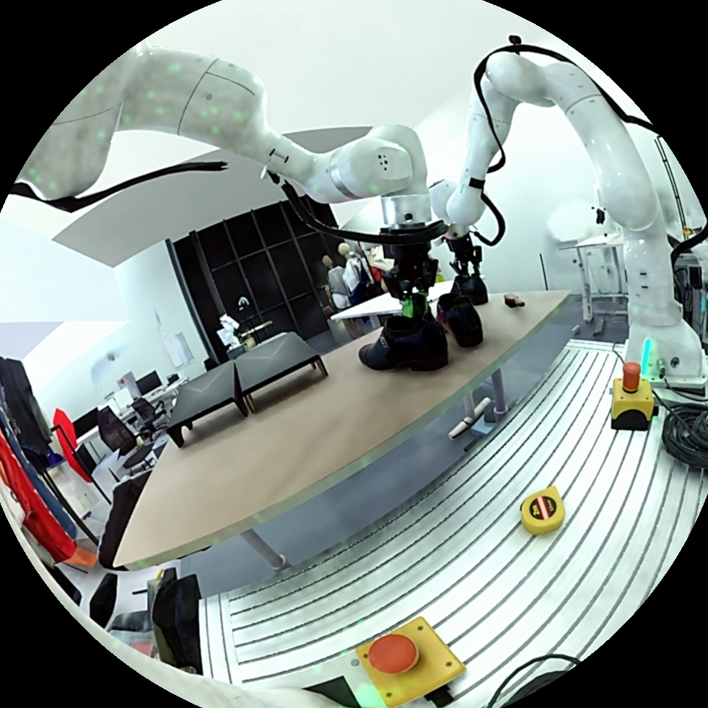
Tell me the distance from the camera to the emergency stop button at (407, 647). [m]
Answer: 0.10
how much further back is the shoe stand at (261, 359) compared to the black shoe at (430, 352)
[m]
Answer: 0.27
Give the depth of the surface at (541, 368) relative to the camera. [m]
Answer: 1.76
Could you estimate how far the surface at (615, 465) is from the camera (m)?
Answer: 0.22
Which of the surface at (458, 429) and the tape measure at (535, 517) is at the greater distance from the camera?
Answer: surface at (458, 429)
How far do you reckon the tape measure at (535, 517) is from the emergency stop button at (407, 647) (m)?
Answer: 0.22
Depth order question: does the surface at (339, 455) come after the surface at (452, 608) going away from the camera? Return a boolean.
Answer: True
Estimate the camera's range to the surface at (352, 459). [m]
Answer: 0.32
